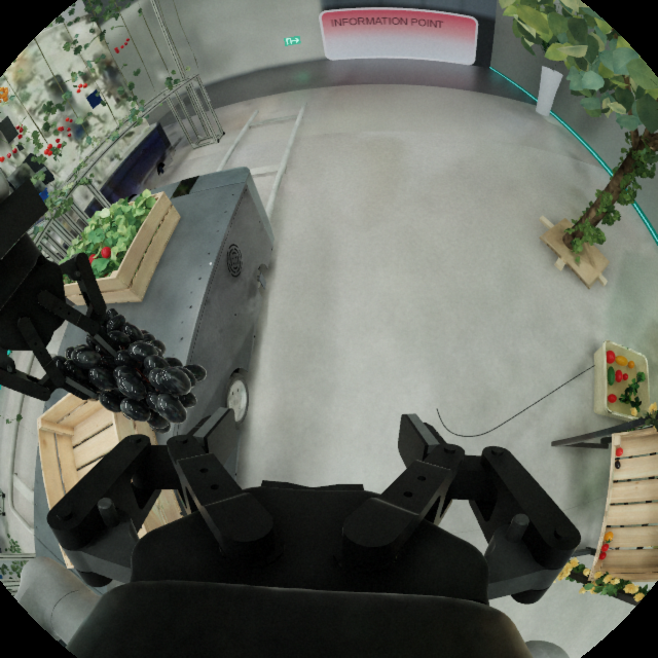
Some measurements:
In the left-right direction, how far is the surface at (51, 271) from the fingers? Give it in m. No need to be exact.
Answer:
0.21 m left
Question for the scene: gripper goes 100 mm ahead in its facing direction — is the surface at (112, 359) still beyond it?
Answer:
nope
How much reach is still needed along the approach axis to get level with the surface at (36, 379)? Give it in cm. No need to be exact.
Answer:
1 cm
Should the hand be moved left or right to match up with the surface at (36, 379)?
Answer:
left
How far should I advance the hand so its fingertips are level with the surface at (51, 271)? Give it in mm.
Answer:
15 mm
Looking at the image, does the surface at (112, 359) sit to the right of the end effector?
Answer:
nope
